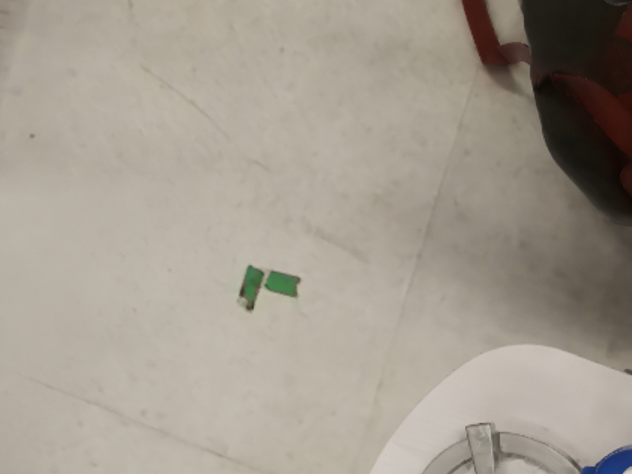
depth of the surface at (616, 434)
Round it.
around 78 centimetres
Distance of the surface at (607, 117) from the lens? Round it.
around 104 centimetres
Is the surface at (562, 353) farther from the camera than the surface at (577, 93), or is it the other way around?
the surface at (577, 93)
